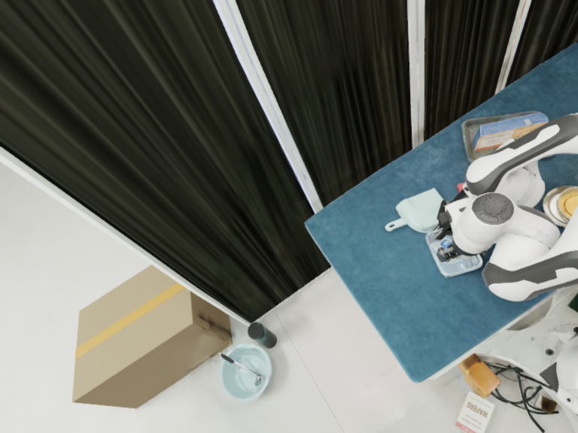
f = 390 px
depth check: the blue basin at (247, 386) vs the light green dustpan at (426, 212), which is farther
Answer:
the blue basin
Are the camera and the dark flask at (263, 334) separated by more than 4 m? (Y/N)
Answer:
N
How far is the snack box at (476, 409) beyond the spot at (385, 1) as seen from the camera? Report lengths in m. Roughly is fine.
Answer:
approx. 0.5 m
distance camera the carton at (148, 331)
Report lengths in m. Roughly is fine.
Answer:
approx. 1.6 m
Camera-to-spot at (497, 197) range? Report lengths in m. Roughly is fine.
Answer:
approx. 0.7 m
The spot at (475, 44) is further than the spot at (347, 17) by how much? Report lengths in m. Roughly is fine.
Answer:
approx. 0.4 m
